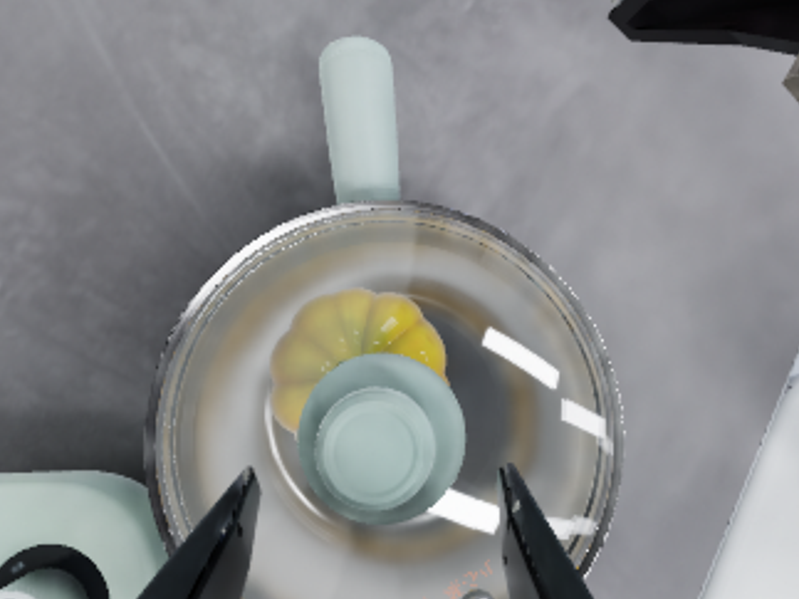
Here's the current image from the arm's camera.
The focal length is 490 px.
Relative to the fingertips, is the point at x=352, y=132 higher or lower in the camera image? In the camera image, the point at x=352, y=132 appears higher than the fingertips.
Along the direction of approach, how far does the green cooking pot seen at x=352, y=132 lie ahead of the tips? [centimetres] It's 13.1cm.
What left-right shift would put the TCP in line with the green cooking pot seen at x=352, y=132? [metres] It comes to 0.017m left.
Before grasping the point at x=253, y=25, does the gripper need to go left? Yes
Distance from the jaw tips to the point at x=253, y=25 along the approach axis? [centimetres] Around 25.4cm forward.
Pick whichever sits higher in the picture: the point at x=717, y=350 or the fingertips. The point at x=717, y=350 is higher in the picture.
